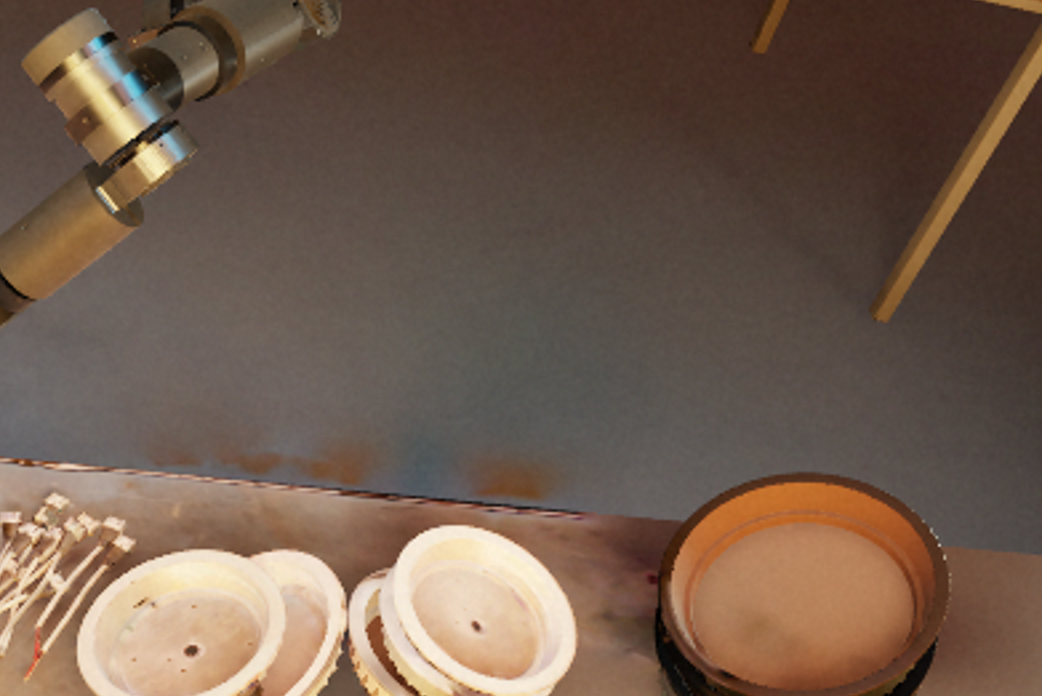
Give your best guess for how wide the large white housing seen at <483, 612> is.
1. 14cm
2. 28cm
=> 1
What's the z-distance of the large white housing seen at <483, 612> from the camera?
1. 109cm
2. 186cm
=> 1
